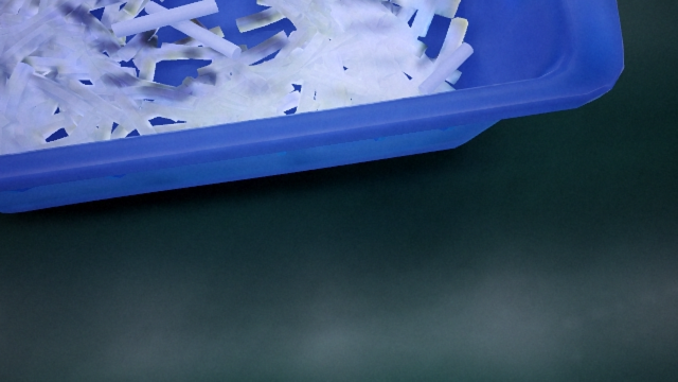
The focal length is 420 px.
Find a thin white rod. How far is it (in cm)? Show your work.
Location: (131, 28)
Edges: (113, 31), (216, 4)
Span in pixels = √((216 - 113)² + (31 - 4)²) = 106 px
Actual span ≈ 3.5 cm
Depth = focal length × actual span / span in pixels = 420 × 3.5 / 106 = 13.9 cm
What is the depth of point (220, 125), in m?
0.09
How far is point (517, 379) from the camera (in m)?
0.13
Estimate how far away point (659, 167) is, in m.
0.15
